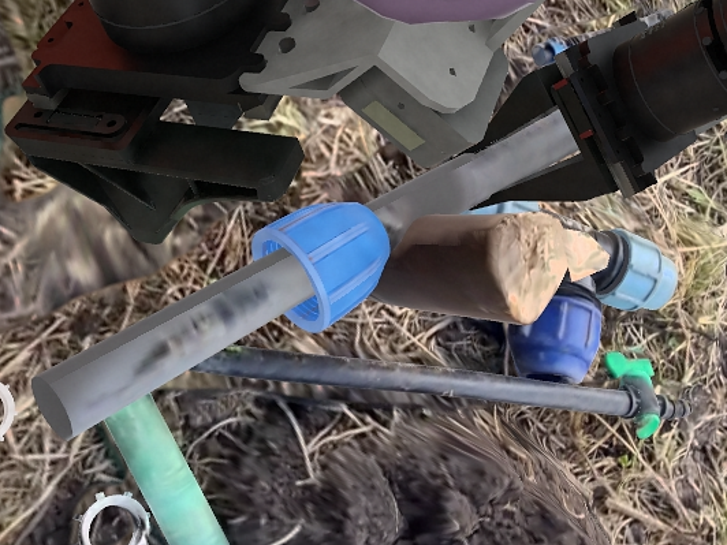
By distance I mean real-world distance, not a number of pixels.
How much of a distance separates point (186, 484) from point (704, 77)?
32.8 cm

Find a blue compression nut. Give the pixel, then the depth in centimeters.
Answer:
[343,253], 39.6 centimeters

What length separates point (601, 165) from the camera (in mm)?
438

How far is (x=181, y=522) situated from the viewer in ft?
1.53

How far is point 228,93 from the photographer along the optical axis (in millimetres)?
271

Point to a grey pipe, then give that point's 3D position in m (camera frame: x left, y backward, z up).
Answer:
[97,373], at (0.095, -0.327, -0.036)

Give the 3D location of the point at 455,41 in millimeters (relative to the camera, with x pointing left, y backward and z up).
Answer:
(-27, -258, 68)

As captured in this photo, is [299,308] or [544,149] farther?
[544,149]

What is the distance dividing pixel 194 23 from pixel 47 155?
0.07 metres

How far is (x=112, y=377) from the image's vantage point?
0.33m

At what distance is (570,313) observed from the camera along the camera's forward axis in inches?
22.69

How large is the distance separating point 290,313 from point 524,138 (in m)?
0.18

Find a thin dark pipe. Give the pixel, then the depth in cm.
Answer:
(351, 373), 52.1 cm

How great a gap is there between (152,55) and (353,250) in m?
0.14

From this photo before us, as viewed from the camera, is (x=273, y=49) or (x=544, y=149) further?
(x=544, y=149)

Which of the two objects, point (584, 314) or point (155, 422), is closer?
point (155, 422)

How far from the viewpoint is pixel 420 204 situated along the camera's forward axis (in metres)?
0.44

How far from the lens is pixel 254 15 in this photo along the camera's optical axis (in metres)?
0.28

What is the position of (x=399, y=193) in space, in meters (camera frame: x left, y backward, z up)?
(-0.018, -0.437, 0.039)

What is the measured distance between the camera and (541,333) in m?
0.58
